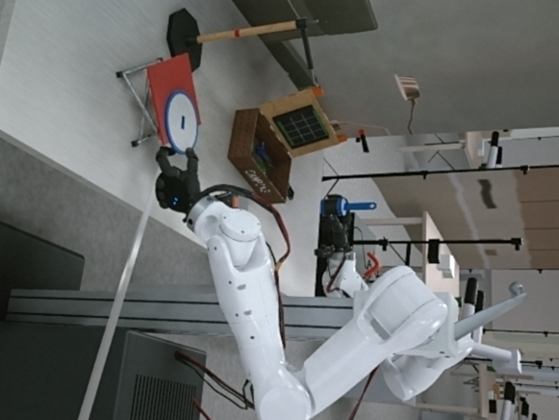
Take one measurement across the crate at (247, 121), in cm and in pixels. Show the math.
Real span ≈ 28.8 cm
Opposite edges: (240, 173), (321, 107)
Span in the image = √((321 - 240)² + (173 - 107)²) = 104 px
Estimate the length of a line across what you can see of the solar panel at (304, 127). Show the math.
Real span ≈ 11.5 cm
Opposite edges: (286, 136), (321, 120)
Span in the image = √((321 - 286)² + (136 - 120)²) = 38 px
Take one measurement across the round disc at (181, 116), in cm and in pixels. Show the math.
Real span ≈ 13.6 cm
Opposite edges: (181, 90), (181, 154)
Span in the image = 154 - 90 = 64 px
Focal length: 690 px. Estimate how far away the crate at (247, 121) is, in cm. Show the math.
Depth = focal length · real span / span in the image = 690 · 28.8 / 104 = 191.1 cm
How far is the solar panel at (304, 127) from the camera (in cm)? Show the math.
Depth = focal length · real span / span in the image = 690 · 11.5 / 38 = 208.8 cm
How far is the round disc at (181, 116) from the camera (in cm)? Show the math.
Depth = focal length · real span / span in the image = 690 · 13.6 / 64 = 146.6 cm
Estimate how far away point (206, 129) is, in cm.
173.8
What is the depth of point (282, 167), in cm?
209.3
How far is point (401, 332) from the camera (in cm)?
122.8
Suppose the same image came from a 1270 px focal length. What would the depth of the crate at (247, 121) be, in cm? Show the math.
Depth = focal length · real span / span in the image = 1270 · 28.8 / 104 = 351.7 cm
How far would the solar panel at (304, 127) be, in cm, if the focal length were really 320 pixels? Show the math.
Depth = focal length · real span / span in the image = 320 · 11.5 / 38 = 96.8 cm
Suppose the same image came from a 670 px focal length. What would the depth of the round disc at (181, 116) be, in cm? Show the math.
Depth = focal length · real span / span in the image = 670 · 13.6 / 64 = 142.4 cm
